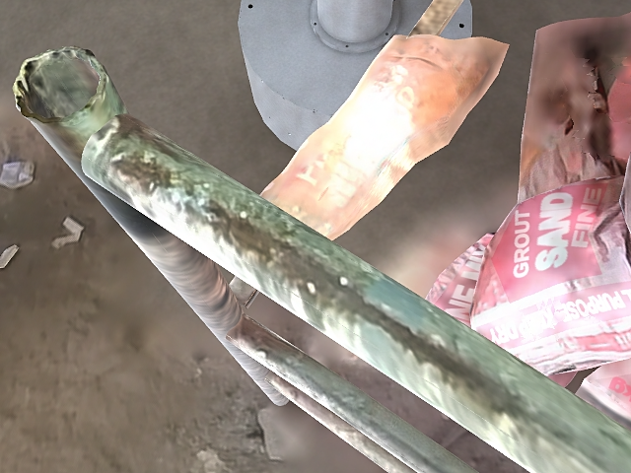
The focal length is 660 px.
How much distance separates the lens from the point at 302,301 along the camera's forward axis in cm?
29.4

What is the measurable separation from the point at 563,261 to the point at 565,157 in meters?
0.346

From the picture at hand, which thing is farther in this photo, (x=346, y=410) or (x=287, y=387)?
(x=287, y=387)

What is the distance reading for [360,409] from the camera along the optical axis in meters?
0.679

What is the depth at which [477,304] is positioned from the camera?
45.62 inches

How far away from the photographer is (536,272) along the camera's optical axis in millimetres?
1074

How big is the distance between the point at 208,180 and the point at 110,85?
6.8 centimetres

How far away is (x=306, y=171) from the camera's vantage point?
760mm

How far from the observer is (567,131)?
1305 mm

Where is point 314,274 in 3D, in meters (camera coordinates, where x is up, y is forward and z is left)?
(-0.017, 0.292, 0.001)

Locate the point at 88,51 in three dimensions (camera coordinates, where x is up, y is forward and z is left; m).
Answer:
(0.088, 0.313, 0.108)

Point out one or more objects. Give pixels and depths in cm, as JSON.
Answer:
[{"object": "green scaffold pipe", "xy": [448, 371], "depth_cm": 27.7}, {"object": "orange sack", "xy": [381, 117], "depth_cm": 76.4}]

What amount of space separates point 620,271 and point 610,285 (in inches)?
1.18

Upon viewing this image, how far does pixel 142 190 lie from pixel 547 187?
1.144 m

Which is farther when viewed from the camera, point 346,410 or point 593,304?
point 593,304

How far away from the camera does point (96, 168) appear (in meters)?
0.319

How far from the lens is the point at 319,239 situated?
30.3cm

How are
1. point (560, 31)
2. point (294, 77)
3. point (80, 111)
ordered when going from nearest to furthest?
point (80, 111), point (560, 31), point (294, 77)
